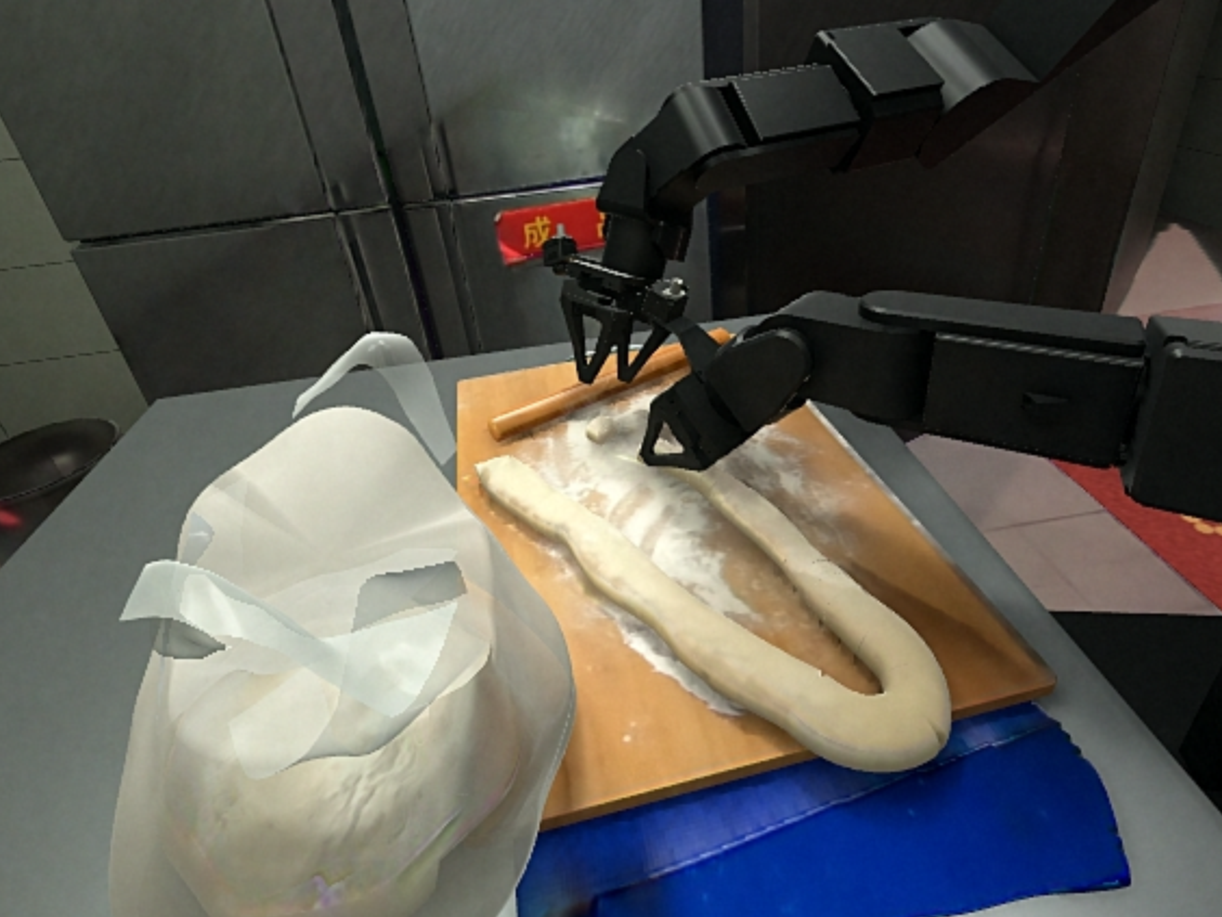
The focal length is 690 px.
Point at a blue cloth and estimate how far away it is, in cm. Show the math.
Location: (811, 820)
Opposite edges: (516, 907), (1104, 788)
Span in the image = sqrt((1104 - 516)^2 + (907 - 788)^2) = 600 px
Physical span: about 29.7 cm
Depth = focal length * physical span / span in the image = 690 * 29.7 / 600 = 34.2 cm
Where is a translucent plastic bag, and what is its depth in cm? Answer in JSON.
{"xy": [291, 733], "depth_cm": 24.0}
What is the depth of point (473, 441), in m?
0.659
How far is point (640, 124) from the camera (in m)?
1.287
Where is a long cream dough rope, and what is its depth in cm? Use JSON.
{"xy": [737, 675], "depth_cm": 38.8}
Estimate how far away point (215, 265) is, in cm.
132.4
